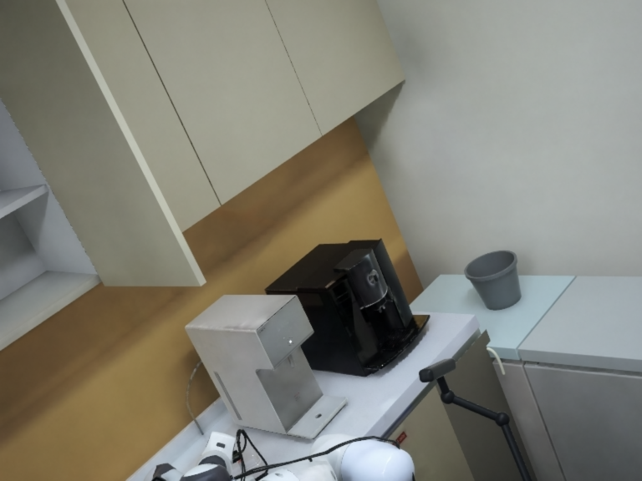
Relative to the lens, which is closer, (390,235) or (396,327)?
(396,327)

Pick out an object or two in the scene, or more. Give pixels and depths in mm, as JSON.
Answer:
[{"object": "black coffee machine", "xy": [357, 300], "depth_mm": 2509}, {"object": "grey bin", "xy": [497, 266], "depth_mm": 2968}, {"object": "grey box", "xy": [317, 423], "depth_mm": 2393}, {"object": "cabinet door", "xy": [66, 117], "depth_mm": 1803}]

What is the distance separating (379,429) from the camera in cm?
233.5

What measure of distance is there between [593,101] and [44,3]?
63.68 inches

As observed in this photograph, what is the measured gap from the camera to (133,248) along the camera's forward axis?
1919 millimetres

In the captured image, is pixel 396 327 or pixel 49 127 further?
pixel 396 327

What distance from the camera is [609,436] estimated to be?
256.1 cm

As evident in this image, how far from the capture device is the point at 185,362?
2641 mm

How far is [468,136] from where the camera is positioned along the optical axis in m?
2.880

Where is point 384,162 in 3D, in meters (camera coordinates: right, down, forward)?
(0.243, -0.301, 3.208)

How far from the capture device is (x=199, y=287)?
268.2cm

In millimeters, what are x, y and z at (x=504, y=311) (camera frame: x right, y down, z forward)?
(630, 243, 2864)

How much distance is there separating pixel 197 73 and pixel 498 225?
1.266 meters

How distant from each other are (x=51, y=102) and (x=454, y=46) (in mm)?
1412

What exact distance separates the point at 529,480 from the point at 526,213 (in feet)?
3.950

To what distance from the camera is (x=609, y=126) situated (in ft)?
8.254

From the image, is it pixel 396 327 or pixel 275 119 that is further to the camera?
pixel 396 327

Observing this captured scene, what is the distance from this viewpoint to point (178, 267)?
183.9cm
